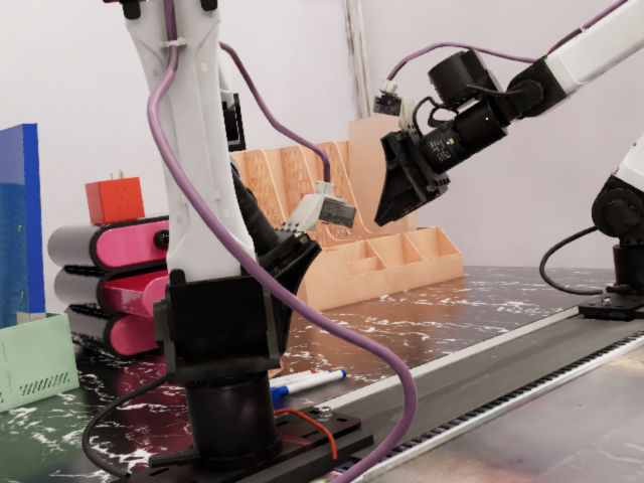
deeper of the surface at (171, 448) and the orange red box at (123, 207):
the orange red box at (123, 207)
sensor-to-white marker at (304, 385) distance:
0.773 m
shallower of the surface at (171, 44) and the surface at (501, 219):
the surface at (171, 44)
the green file rack at (29, 347) camera distance:
0.867 m
the surface at (166, 52) distance to camera:
0.505 m
dist the orange red box at (123, 207) to the white marker at (304, 385):
0.424 m
